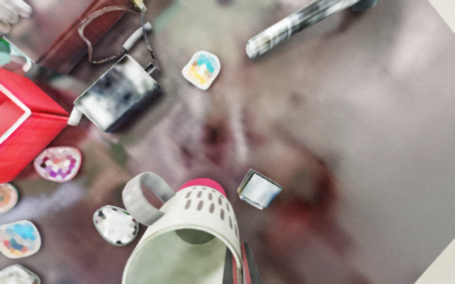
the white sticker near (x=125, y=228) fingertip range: 0.20 m
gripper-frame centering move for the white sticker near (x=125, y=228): left: 0.18 m; down: 0.02 m
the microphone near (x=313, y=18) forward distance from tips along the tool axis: 0.03 m
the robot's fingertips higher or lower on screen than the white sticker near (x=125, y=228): lower
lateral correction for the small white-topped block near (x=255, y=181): right
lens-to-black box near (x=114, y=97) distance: 0.20 m
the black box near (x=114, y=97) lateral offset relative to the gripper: left: 0.17 m
